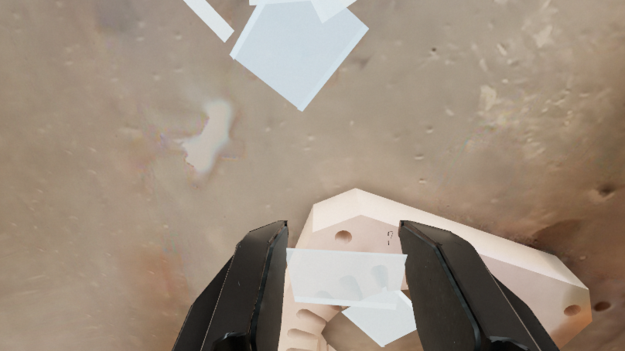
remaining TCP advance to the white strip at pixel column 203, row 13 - 3.8 centimeters.
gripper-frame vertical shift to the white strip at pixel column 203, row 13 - Up 5.8 centimeters.
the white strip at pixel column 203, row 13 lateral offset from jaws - Left 4.8 centimeters.
